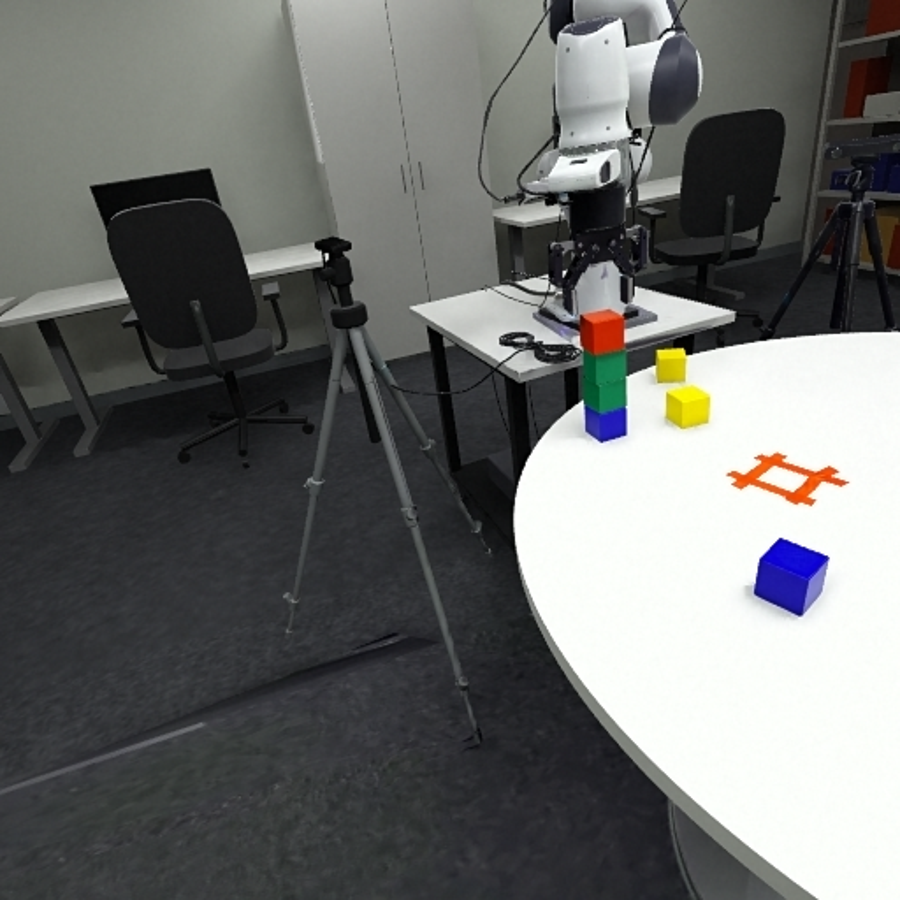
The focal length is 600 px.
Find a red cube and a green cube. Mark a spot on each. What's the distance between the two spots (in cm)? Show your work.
Red cube: at (593, 331), depth ≈ 85.8 cm
Green cube: at (614, 368), depth ≈ 89.7 cm
Difference in the image plane ≈ 6.3 cm
Depth difference = 89.7 − 85.8 = 3.9 cm
Total distance = √(difference in the image plane² + depth difference²) = √(6.3² + 3.9²) = 7.4 cm
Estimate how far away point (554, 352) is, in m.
1.381
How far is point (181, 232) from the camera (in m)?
2.240
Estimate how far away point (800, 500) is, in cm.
75.3
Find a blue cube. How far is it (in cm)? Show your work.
Location: (788, 584)
Edge pixels: (757, 563), (822, 589)
Apparent span = √((822 − 757)² + (589 − 563)²) = 70 px
True span ≈ 7.0 cm
Depth = focal length × true span / apparent span = 600 × 7.0 / 70 = 60.0 cm
